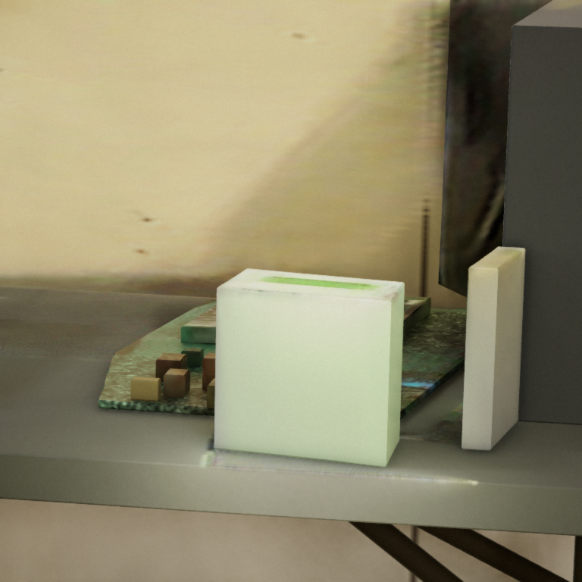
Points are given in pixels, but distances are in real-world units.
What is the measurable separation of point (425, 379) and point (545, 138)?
301mm

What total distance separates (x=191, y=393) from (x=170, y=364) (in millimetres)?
50

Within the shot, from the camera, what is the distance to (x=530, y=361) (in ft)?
7.116

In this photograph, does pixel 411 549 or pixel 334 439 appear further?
pixel 411 549

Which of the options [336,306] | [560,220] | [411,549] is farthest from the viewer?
[411,549]

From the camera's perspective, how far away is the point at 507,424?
213.5cm

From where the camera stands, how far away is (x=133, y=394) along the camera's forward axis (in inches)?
86.27

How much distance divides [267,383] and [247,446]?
6.1 centimetres

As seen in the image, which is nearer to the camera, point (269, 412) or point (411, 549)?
point (269, 412)

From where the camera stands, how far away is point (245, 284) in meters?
2.047

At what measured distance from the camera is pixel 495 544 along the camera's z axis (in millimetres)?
2429

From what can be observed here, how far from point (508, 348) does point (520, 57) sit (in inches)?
10.32

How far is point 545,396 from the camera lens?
2.174m

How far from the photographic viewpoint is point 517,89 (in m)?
2.119

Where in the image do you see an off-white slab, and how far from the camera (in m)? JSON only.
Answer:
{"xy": [502, 388], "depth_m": 2.101}

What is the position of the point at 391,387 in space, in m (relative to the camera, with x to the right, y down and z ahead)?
(0.087, 0.083, 2.024)

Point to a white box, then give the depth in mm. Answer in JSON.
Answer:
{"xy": [314, 351], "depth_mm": 2019}

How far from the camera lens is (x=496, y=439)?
2099mm

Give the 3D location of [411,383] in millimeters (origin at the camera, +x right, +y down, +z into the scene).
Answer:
(118, 90, 2283)
